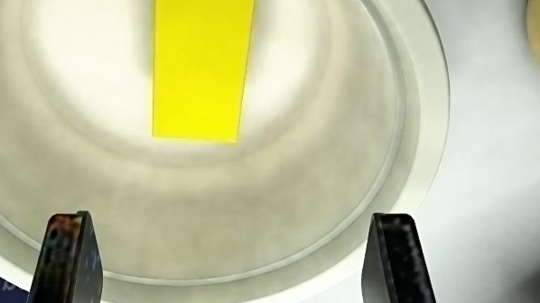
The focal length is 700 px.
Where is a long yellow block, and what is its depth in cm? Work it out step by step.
Pixel: (200, 44)
Endpoints: (153, 32), (249, 40)
Size in the image = √((249 − 153)² + (40 − 32)²) = 96 px
Actual size ≈ 2.8 cm
Depth = focal length × actual size ÷ size in the image = 700 × 2.8 ÷ 96 = 20.4 cm
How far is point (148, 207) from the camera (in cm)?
26.4
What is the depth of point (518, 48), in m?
0.247
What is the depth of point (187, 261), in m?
0.252
